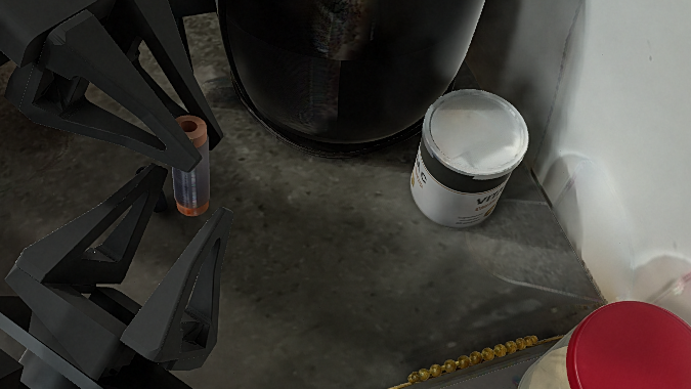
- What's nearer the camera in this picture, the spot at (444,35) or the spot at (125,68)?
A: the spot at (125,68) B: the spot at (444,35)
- A
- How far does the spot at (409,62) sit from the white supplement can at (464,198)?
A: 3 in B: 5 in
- B
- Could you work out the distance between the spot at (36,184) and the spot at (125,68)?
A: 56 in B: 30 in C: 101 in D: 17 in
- D
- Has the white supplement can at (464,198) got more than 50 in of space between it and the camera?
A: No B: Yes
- A
